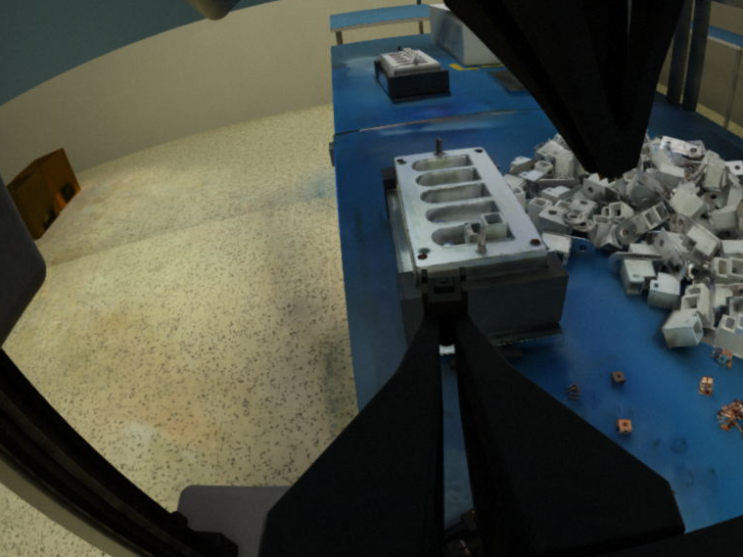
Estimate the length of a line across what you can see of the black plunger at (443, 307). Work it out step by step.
True size ≈ 1.0 cm
Edges: (422, 308), (467, 306)
Size in pixels = sqrt((467 - 422)^2 + (308 - 306)^2) = 45 px
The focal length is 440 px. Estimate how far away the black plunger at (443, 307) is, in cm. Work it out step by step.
Depth = focal length * true size / size in pixels = 440 * 1.0 / 45 = 9.8 cm
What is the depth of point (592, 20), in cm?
12.7
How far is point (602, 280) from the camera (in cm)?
32.1
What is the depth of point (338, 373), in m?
1.383
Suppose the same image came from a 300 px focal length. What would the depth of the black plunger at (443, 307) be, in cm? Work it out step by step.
Depth = focal length * true size / size in pixels = 300 * 1.0 / 45 = 6.7 cm
